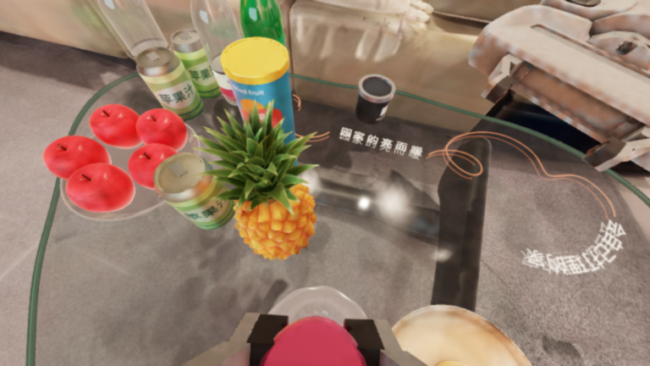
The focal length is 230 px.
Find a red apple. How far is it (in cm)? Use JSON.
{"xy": [100, 188], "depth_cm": 30.6}
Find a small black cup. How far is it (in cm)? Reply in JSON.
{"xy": [379, 90], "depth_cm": 42.9}
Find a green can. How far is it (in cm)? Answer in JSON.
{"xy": [183, 101], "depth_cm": 41.6}
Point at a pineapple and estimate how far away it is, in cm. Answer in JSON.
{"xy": [261, 185], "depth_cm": 20.3}
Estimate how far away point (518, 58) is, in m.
0.215
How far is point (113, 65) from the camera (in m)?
1.100
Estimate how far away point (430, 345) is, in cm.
28.9
